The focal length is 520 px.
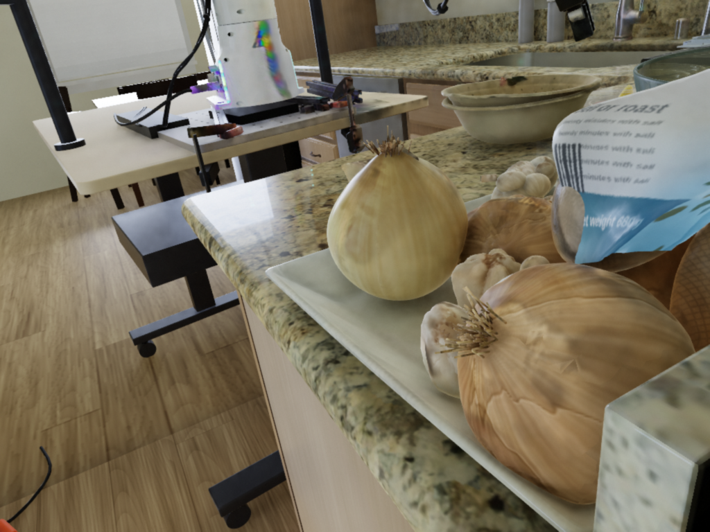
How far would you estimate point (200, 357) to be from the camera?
200.0 centimetres

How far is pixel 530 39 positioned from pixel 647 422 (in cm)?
213.2

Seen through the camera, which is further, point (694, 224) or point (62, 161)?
point (62, 161)

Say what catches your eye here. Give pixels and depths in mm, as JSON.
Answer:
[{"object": "brown onion", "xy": [526, 390], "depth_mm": 177}, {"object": "beige bowl", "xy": [537, 113], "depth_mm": 644}, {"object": "grey cylinder", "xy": [523, 7], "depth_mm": 1914}, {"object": "yellow onion", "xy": [374, 226], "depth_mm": 309}]

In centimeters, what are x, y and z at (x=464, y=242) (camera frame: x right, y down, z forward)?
(6.9, -1.5, 33.2)

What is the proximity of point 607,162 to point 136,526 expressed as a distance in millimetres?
1485

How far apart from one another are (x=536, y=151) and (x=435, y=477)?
0.528 meters

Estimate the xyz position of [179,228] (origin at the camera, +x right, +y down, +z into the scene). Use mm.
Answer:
(-490, -103, 1457)

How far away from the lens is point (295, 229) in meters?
0.523

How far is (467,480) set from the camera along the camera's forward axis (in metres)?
0.224

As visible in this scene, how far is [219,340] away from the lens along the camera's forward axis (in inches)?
82.46

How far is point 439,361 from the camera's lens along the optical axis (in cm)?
24.3

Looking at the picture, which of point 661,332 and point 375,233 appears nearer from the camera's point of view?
point 661,332

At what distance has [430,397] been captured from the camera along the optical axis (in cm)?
23.9

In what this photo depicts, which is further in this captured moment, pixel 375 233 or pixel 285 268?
pixel 285 268

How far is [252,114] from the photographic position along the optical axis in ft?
3.252

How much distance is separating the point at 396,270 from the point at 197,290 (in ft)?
6.170

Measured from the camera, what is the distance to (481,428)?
0.196 metres
